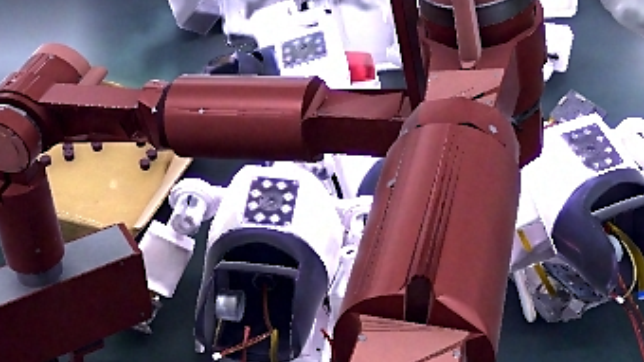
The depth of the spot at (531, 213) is 97.8 centimetres.
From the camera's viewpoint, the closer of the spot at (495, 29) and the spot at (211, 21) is the spot at (495, 29).
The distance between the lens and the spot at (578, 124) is 104.3 centimetres.
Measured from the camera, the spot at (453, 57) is 62.3 centimetres away.
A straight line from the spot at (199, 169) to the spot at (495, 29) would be 71.9 centimetres long.
